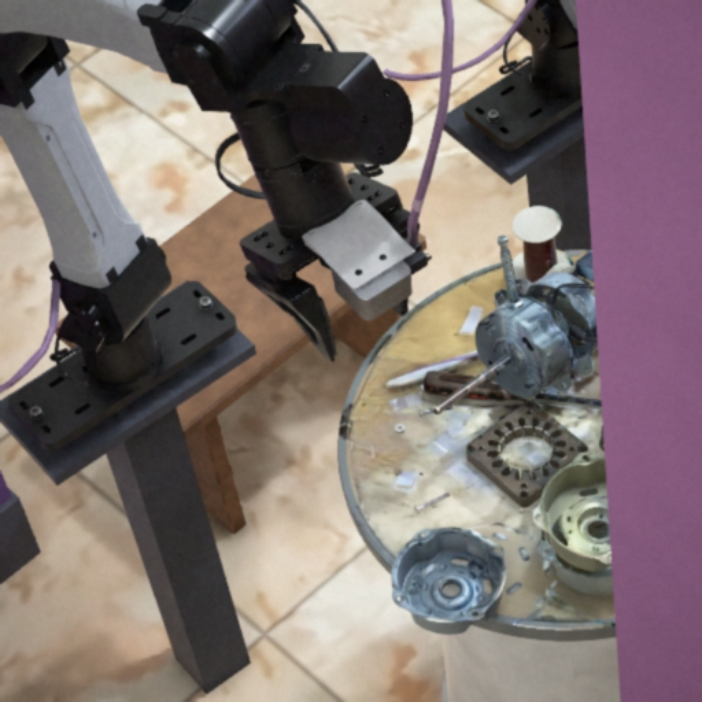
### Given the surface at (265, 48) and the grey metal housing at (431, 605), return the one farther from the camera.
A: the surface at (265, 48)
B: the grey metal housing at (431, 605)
B: the grey metal housing at (431, 605)

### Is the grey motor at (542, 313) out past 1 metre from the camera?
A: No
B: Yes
B: Yes

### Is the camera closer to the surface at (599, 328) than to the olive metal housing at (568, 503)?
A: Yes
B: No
A: Yes

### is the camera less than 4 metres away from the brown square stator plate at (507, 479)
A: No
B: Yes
B: Yes

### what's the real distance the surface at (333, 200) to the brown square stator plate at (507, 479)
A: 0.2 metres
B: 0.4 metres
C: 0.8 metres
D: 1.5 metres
B: 0.4 metres

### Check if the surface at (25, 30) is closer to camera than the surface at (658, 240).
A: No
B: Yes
A: No

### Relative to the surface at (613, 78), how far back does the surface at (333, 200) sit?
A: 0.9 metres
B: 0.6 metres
A: 0.9 metres

